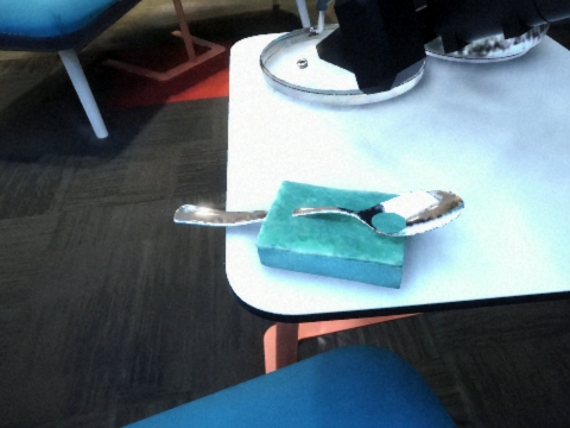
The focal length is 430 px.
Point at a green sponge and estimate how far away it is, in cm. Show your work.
Position in the image: (360, 251)
Edges: (264, 219), (406, 243)
Apparent size = sqrt((406 - 264)^2 + (243 - 219)^2) = 144 px
True size: about 8.0 cm
Distance from the camera = focal length * true size / apparent size = 430 * 8.0 / 144 = 23.9 cm
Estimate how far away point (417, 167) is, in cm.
31.3
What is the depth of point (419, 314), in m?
0.940
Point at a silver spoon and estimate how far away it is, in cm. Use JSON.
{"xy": [419, 216], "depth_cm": 24.2}
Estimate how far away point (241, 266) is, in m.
0.248
